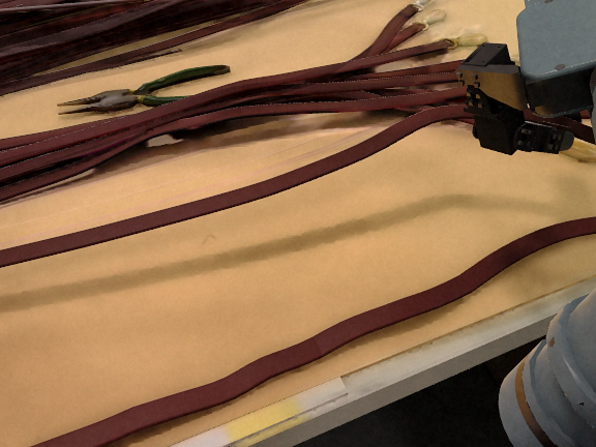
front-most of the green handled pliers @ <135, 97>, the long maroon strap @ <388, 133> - The long maroon strap
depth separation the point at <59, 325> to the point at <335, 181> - 10.7 centimeters
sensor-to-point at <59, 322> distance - 44.3 centimeters
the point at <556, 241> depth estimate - 49.1 centimeters
